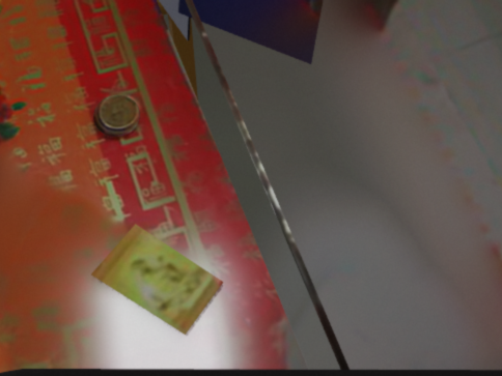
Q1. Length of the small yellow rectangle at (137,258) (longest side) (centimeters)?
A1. About 5.5 centimeters

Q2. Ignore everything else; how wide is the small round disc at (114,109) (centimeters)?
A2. About 2.5 centimeters

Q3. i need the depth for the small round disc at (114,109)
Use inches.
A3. About 16.1 inches

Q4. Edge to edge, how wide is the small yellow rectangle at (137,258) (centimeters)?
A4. About 3.2 centimeters

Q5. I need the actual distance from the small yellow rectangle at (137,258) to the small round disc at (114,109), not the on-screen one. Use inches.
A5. About 3.3 inches

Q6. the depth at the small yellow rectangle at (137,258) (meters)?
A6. About 0.379 meters

